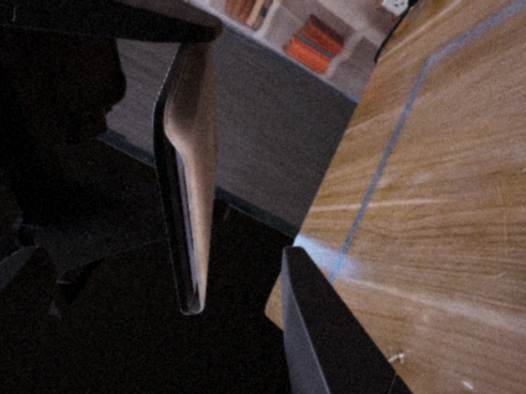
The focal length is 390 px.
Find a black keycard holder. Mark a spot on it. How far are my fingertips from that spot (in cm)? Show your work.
Where the fingertips would meet: at (167, 262), depth ≈ 8.8 cm
Black keycard holder: at (189, 116), depth ≈ 8.9 cm
Forward = object depth - fingertip depth = 8.9 - 8.8 = 0.1 cm
Right of the fingertips ≈ 0.5 cm
Down from the fingertips ≈ -3.3 cm
Straight-line distance = sqrt(forward^2 + right^2 + down^2) = sqrt(0.1^2 + 0.5^2 + (-3.3)^2) = 3.3 cm
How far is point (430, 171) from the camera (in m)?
0.451
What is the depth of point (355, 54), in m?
0.958
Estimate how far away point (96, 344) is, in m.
1.798
